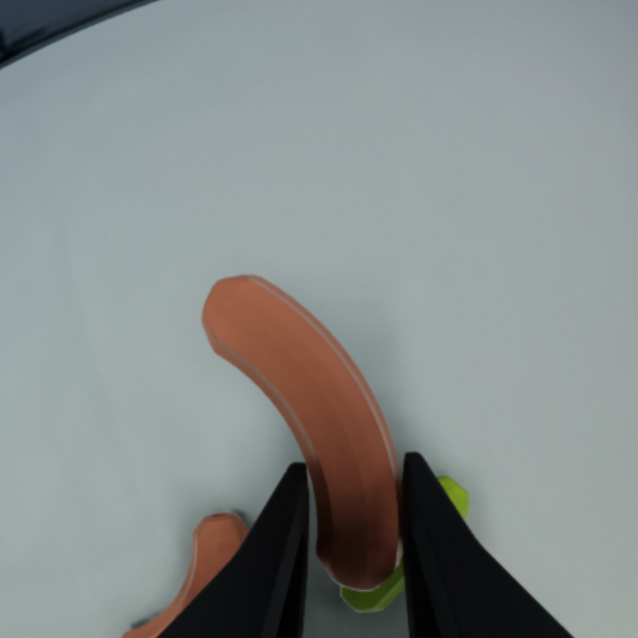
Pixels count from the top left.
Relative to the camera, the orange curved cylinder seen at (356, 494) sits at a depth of 0.097 metres.
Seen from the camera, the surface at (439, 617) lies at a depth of 0.062 metres.
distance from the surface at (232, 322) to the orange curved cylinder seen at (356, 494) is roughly 0.043 metres
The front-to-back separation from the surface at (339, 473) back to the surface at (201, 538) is 0.048 metres.
